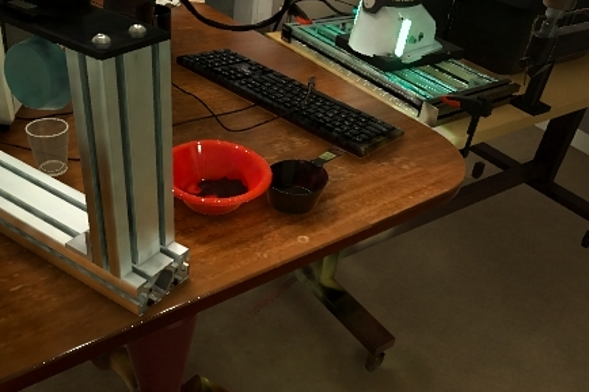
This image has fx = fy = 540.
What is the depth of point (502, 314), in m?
1.73
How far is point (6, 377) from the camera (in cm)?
47.6
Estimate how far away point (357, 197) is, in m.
0.78
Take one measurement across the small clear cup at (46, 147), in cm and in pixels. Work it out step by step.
Actual size ≈ 4.4 cm
Endpoints: (31, 149), (67, 145)
Apparent size = √((67 - 31)² + (149 - 145)²) = 36 px
